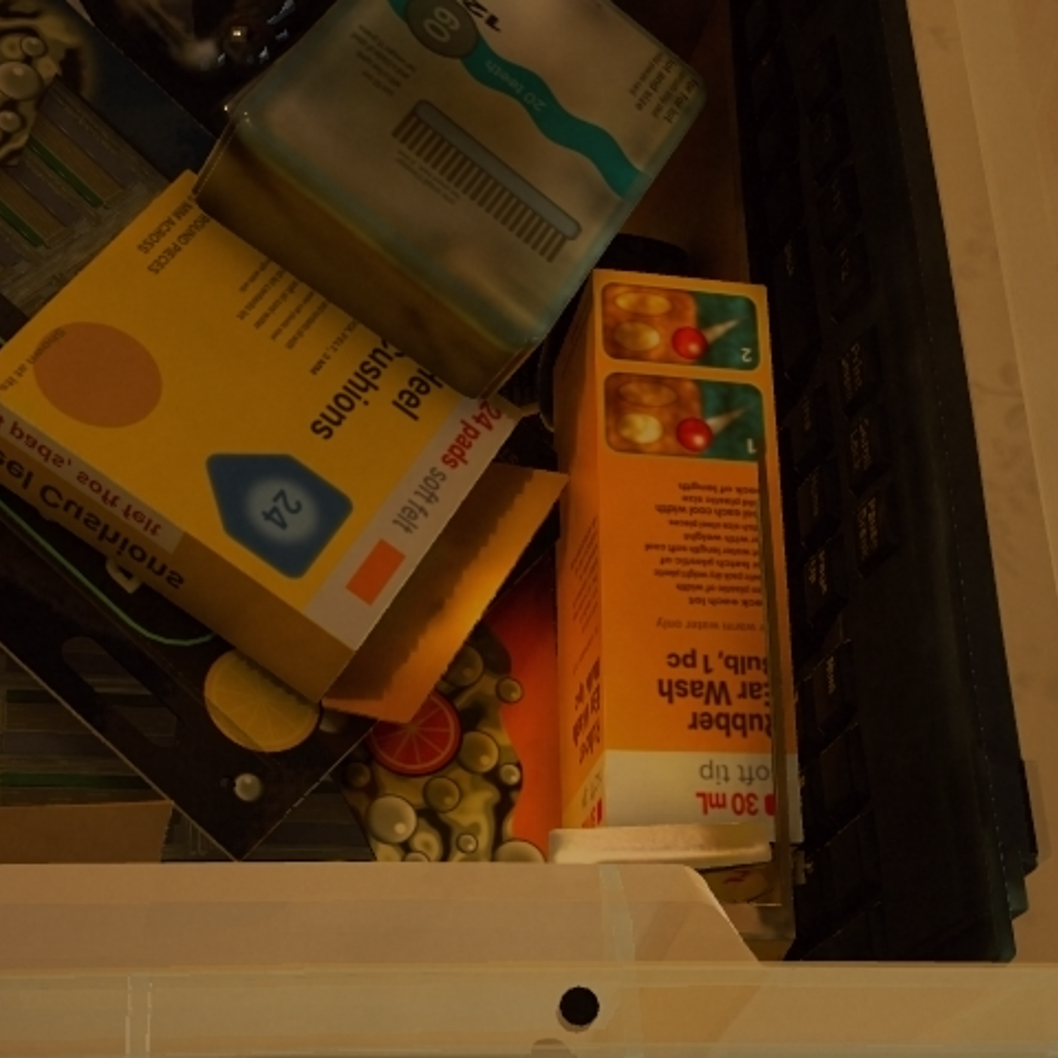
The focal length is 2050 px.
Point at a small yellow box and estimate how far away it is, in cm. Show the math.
Pixel: (212, 417)
Edges: (53, 297), (491, 603)
Size in pixels = sqrt((491 - 53)^2 + (603 - 297)^2) = 534 px
Actual size: about 10.8 cm
Distance = focal length * actual size / size in pixels = 2050 * 10.8 / 534 = 41.5 cm
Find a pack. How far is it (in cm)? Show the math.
Pixel: (437, 117)
Edges: (304, 34), (605, 247)
Size in pixels = sqrt((605 - 304)^2 + (247 - 34)^2) = 369 px
Actual size: about 7.9 cm
Distance = focal length * actual size / size in pixels = 2050 * 7.9 / 369 = 43.9 cm
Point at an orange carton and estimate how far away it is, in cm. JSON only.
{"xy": [673, 629], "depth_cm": 42.1}
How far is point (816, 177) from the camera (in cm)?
47.4
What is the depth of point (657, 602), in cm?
42.3
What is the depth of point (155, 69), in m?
0.49
